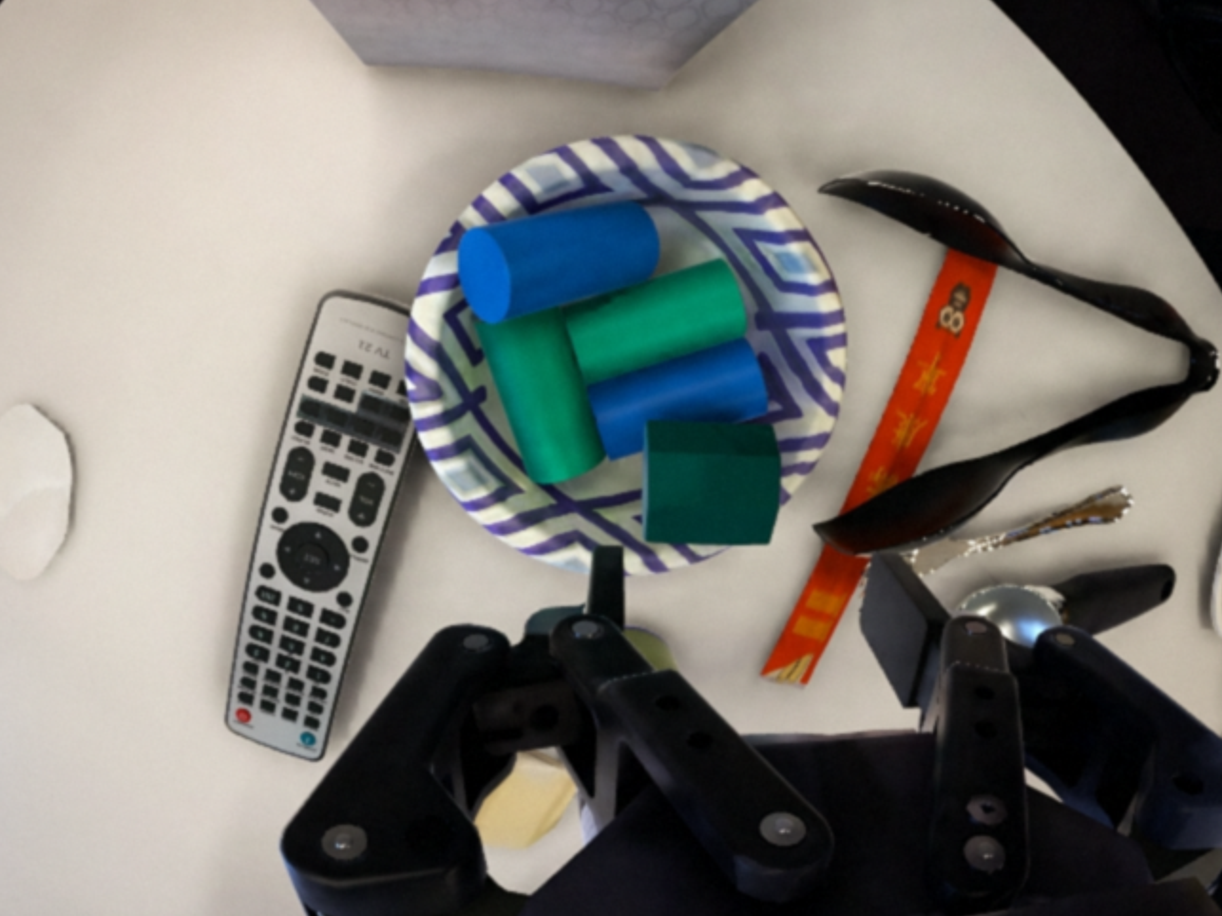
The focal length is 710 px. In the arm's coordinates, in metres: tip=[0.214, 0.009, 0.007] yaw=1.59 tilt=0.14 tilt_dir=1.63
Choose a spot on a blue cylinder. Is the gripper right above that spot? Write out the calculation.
Blue cylinder: at (620, 230)
Spot straight below the gripper: (700, 509)
Gap right in the image ~ -0.022 m
Gap up in the image ~ 0.081 m
Image right, in the arm's axes = (cos(yaw), sin(yaw)) = (cos(1.59), sin(1.59)) = (-0.019, 1.000)
Image up, in the arm's axes = (-sin(yaw), cos(yaw)) = (-1.000, -0.019)
Move = gap right * image right + gap up * image up = -0.022 * (-0.019, 1.000) + 0.081 * (-1.000, -0.019) = (-0.081, -0.024) m
New position = tip + move = (0.214, 0.009) + (-0.081, -0.024) = (0.133, -0.015) m
Distance to move = sqrt((-0.081)**2 + (-0.024)**2) = 0.084 m
Lined up (within 0.02 m)? 0.084 >= 0.02, so no
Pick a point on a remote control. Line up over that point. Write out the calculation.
Remote control: at (352, 485)
Spot straight below the gripper: (700, 509)
Gap right in the image ~ -0.114 m
Gap up in the image ~ -0.008 m, ignoring height (the point only appears above the landing spot because of the viewpoint)
Image right, in the arm's axes = (cos(yaw), sin(yaw)) = (cos(1.59), sin(1.59)) = (-0.019, 1.000)
Image up, in the arm's axes = (-sin(yaw), cos(yaw)) = (-1.000, -0.019)
Move = gap right * image right + gap up * image up = -0.114 * (-0.019, 1.000) + (-0.008) * (-1.000, -0.019) = (0.010, -0.114) m
New position = tip + move = (0.214, 0.009) + (0.010, -0.114) = (0.224, -0.105) m
Distance to move = sqrt(0.010**2 + (-0.114)**2) = 0.114 m
Lined up before moving (within 0.02 m)? 0.114 >= 0.02, so no
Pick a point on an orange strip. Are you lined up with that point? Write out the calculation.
Orange strip: at (960, 308)
Spot straight below the gripper: (700, 509)
Gap right in the image ~ 0.130 m
Gap up in the image ~ 0.063 m
Image right, in the arm's axes = (cos(yaw), sin(yaw)) = (cos(1.59), sin(1.59)) = (-0.019, 1.000)
Image up, in the arm's axes = (-sin(yaw), cos(yaw)) = (-1.000, -0.019)
Move = gap right * image right + gap up * image up = 0.130 * (-0.019, 1.000) + 0.063 * (-1.000, -0.019) = (-0.065, 0.129) m
New position = tip + move = (0.214, 0.009) + (-0.065, 0.129) = (0.149, 0.138) m
Distance to move = sqrt((-0.065)**2 + 0.129**2) = 0.144 m
Lined up (within 0.02 m)? 0.144 >= 0.02, so no
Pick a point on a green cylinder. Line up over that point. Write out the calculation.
Green cylinder: at (618, 320)
Spot straight below the gripper: (700, 509)
Gap right in the image ~ -0.021 m
Gap up in the image ~ 0.052 m
Image right, in the arm's axes = (cos(yaw), sin(yaw)) = (cos(1.59), sin(1.59)) = (-0.019, 1.000)
Image up, in the arm's axes = (-sin(yaw), cos(yaw)) = (-1.000, -0.019)
Move = gap right * image right + gap up * image up = -0.021 * (-0.019, 1.000) + 0.052 * (-1.000, -0.019) = (-0.052, -0.022) m
New position = tip + move = (0.214, 0.009) + (-0.052, -0.022) = (0.162, -0.013) m
Distance to move = sqrt((-0.052)**2 + (-0.022)**2) = 0.056 m
Lined up before moving (within 0.02 m)? 0.056 >= 0.02, so no
